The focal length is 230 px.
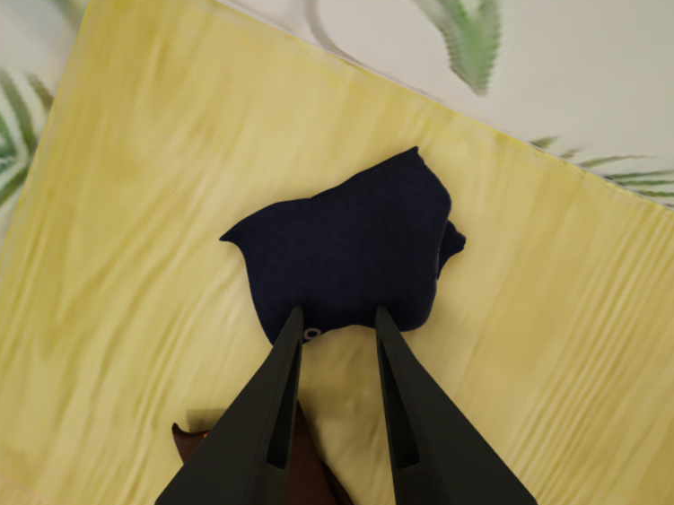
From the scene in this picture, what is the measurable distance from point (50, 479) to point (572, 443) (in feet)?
1.109

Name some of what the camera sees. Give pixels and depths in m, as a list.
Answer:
- navy sock [324,239]: 0.122 m

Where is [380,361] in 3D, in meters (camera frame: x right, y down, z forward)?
(0.021, 0.052, 0.110)

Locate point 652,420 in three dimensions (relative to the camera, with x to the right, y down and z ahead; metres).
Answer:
(0.192, 0.102, 0.142)

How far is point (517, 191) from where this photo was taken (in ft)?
0.450

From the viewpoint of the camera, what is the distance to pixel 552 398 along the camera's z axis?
142mm

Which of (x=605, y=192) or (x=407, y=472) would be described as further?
(x=605, y=192)

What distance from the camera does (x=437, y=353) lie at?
0.466ft

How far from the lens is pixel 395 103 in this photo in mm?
136

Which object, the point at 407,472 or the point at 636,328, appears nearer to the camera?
the point at 407,472

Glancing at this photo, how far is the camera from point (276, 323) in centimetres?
12.5

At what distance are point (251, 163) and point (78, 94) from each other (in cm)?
11.5

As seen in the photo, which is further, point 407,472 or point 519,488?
point 407,472

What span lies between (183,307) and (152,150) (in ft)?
0.325

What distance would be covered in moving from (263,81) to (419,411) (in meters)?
0.178

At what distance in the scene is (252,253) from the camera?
0.125 meters

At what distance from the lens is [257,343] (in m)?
0.144

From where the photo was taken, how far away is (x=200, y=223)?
14.1 cm
